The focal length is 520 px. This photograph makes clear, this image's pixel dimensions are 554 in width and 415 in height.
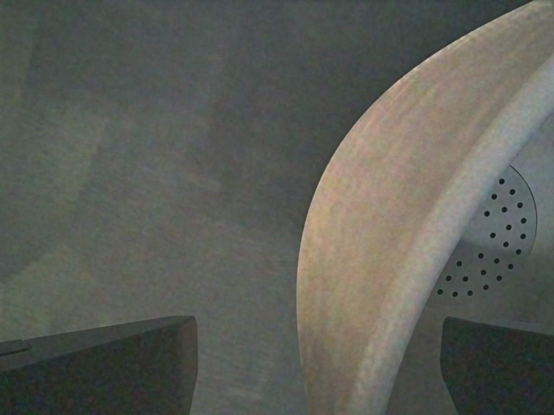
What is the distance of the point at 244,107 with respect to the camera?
149 millimetres

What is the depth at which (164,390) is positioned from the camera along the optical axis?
0.221 ft

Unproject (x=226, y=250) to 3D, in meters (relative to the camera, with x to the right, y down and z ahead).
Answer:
(-0.015, 0.013, 0.156)

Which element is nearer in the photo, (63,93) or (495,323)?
(495,323)

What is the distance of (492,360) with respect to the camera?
7.0 cm

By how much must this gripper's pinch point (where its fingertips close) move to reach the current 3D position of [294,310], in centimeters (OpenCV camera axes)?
(-0.2, 1.0, 7.3)

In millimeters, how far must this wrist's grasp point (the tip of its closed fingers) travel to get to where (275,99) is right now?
80

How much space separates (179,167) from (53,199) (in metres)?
0.037

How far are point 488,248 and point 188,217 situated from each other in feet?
0.301

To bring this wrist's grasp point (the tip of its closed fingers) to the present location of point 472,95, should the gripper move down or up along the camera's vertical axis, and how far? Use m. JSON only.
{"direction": "up", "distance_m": 0.034}

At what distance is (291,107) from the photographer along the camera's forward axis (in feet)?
0.492

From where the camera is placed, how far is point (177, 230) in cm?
15.4

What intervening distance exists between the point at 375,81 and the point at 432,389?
0.090m

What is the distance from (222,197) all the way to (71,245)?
0.046 metres

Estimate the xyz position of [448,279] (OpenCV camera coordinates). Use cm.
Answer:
(5.3, 2.2, 16.1)

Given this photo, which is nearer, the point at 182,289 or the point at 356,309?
the point at 356,309

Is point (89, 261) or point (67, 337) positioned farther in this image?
point (89, 261)

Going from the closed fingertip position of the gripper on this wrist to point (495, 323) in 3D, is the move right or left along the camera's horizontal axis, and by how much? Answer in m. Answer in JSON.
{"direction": "right", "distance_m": 0.023}

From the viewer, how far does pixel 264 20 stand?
14.4 cm

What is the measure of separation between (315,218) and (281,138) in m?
0.063

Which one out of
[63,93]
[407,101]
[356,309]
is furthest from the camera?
[63,93]

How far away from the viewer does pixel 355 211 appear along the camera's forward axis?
6.8cm

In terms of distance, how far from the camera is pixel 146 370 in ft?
0.200

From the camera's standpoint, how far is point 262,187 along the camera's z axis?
0.505 ft

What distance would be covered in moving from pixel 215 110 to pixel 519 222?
0.321 feet

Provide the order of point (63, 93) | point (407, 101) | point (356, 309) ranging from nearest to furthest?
1. point (356, 309)
2. point (407, 101)
3. point (63, 93)

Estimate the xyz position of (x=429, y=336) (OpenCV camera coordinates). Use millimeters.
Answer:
(48, 41, 163)
